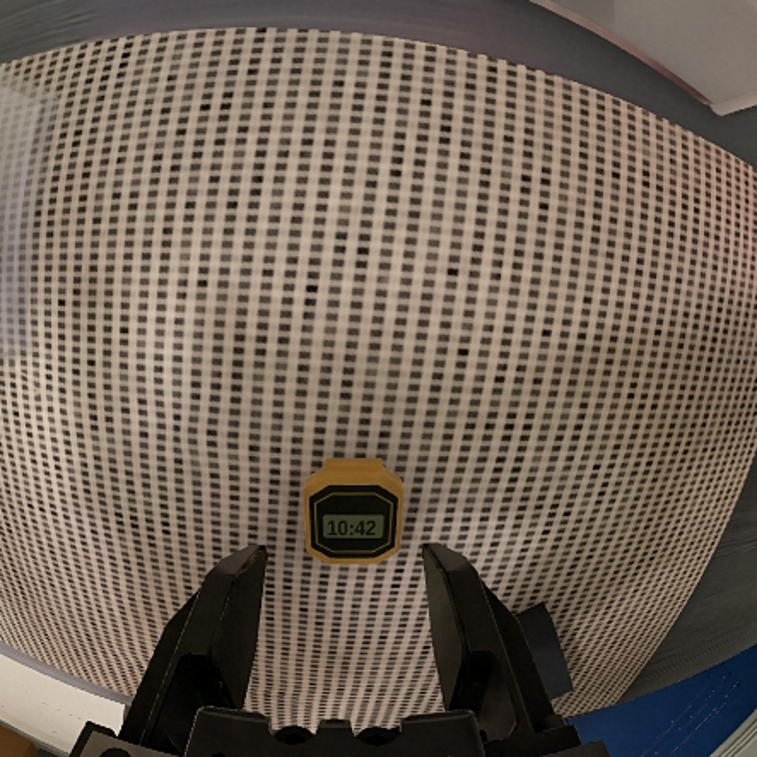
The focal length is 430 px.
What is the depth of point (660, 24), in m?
0.078
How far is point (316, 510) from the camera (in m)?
0.125
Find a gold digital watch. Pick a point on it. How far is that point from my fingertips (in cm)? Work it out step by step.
Where the fingertips would meet: at (342, 547), depth ~ 11.8 cm
Gold digital watch: at (368, 499), depth ~ 12.5 cm
Ahead = object depth - fingertip depth = 12.5 - 11.8 = 0.7 cm
Right of the fingertips ~ 0.8 cm
Down from the fingertips ~ -1.3 cm
Distance = sqrt(ahead**2 + right**2 + down**2) = sqrt(0.7**2 + 0.8**2 + (-1.3)**2) = 1.7 cm
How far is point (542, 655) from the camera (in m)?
0.137
